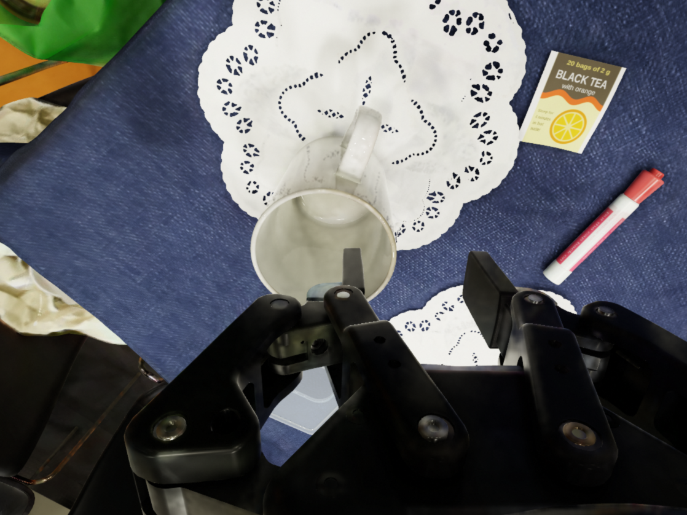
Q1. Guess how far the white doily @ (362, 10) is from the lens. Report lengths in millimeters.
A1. ~288 millimetres

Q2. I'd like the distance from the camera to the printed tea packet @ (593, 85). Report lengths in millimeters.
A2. ~305 millimetres

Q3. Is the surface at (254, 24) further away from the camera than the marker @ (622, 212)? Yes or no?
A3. no

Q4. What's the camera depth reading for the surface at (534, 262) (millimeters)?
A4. ~392 millimetres

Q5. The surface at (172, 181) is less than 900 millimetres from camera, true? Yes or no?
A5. yes

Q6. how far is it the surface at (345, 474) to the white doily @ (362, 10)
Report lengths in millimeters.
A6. ~301 millimetres

